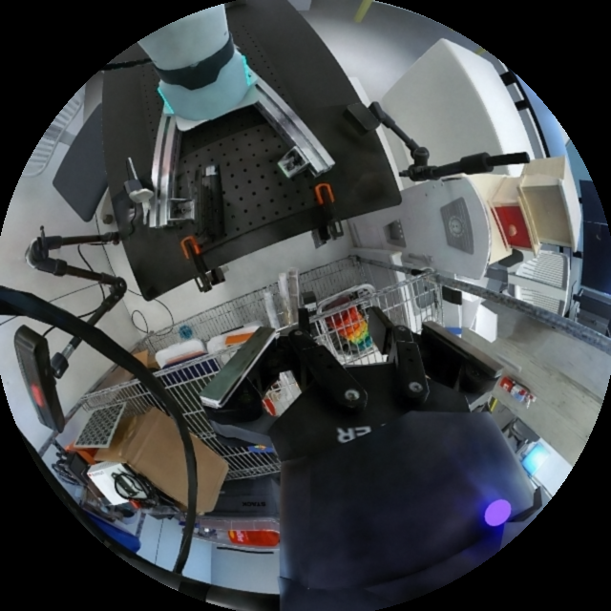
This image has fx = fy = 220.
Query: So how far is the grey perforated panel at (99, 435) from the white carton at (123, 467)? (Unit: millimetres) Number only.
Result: 115
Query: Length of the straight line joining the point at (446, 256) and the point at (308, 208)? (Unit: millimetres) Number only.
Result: 399
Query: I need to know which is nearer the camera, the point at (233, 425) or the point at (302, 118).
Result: point at (233, 425)
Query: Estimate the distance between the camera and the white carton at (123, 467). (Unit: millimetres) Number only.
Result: 298
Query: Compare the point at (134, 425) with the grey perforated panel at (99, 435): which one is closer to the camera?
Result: grey perforated panel at (99, 435)
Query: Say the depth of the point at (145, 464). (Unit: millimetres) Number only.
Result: 341
